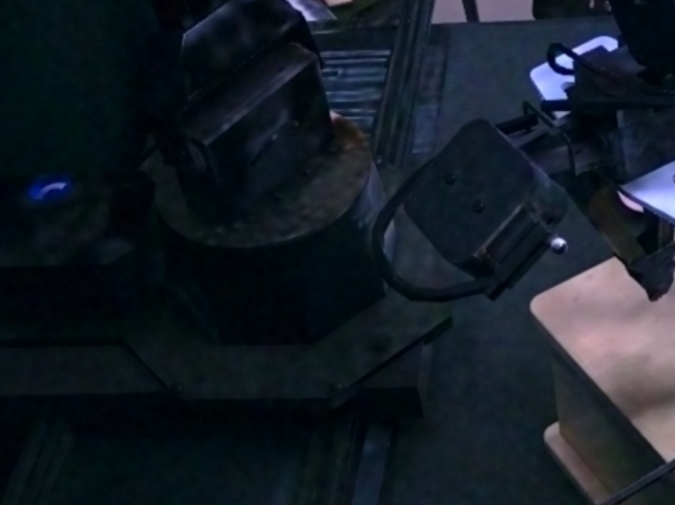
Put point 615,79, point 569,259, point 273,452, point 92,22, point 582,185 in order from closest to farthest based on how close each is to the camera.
point 615,79 → point 582,185 → point 273,452 → point 569,259 → point 92,22

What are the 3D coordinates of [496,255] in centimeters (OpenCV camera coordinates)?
(5.7, 0.1, 50.9)

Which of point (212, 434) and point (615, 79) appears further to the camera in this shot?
point (212, 434)

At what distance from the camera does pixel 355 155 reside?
30.92 inches

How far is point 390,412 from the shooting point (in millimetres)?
775

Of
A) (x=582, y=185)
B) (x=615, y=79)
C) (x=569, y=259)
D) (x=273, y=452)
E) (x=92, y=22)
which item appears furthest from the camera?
(x=92, y=22)

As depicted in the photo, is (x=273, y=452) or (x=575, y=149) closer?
(x=575, y=149)

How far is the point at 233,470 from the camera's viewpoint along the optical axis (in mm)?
793

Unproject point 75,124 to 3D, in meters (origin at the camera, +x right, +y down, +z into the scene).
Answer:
(-0.187, -0.092, 1.012)

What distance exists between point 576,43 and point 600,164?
1.702 feet

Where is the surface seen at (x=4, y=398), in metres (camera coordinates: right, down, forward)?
(-0.189, 0.083, 0.812)

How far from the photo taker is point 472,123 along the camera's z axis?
1.749 feet

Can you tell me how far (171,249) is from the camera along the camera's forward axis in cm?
78.4

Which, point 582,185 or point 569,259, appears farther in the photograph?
point 569,259

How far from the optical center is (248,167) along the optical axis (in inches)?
29.58

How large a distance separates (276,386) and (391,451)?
74 millimetres

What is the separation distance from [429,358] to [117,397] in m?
0.176

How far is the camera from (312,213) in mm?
755

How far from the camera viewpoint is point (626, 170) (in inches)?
21.10

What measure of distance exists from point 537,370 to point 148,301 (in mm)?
230

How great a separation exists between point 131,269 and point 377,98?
0.284 meters

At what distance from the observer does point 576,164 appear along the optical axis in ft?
1.710
